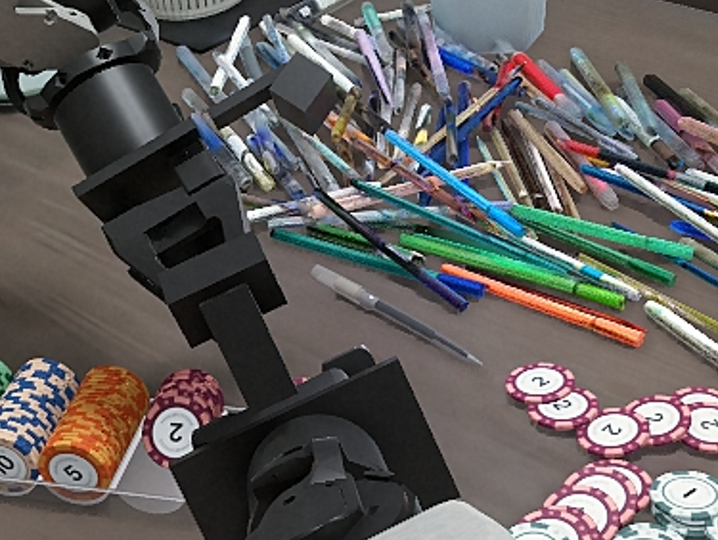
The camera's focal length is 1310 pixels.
the clear plastic chip tray at (146, 498) ↔ the spot at pixel (537, 265) distance: 31.4 cm
the spot at pixel (148, 142) ↔ the spot at pixel (121, 108) distance: 3.9 cm
the clear plastic chip tray at (146, 498) observed depth: 67.5 cm
